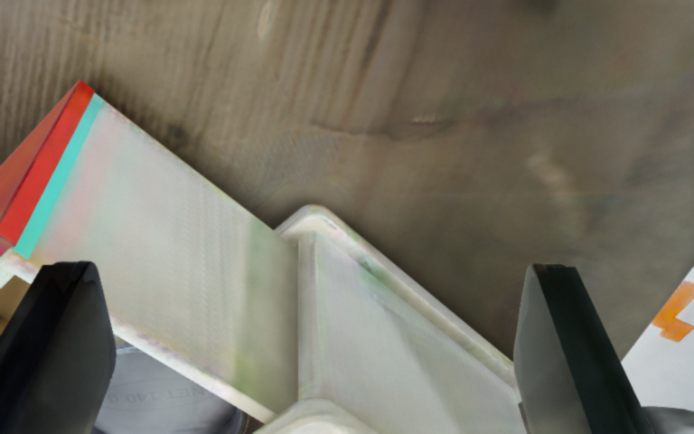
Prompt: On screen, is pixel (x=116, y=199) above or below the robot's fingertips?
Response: Above.

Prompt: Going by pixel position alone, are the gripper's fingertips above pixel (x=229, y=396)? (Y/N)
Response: Y.

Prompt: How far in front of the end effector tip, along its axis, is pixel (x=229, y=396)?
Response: About 0.052 meters.

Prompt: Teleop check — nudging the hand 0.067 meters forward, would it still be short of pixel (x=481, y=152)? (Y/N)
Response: Y.

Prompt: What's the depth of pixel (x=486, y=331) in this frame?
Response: About 0.337 meters.

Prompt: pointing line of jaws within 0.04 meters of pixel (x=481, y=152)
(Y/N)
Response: N.

